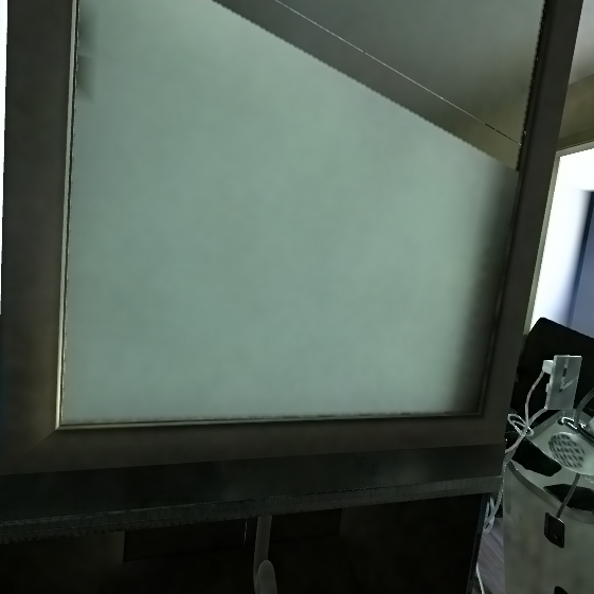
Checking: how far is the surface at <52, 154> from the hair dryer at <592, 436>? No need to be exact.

1.15 meters

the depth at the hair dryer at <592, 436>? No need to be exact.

0.66 meters

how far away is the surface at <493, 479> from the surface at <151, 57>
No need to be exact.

0.94 meters

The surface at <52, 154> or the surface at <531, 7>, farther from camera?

The surface at <531, 7>

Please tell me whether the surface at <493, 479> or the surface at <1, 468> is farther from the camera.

The surface at <493, 479>

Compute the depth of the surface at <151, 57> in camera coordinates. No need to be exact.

0.27 meters

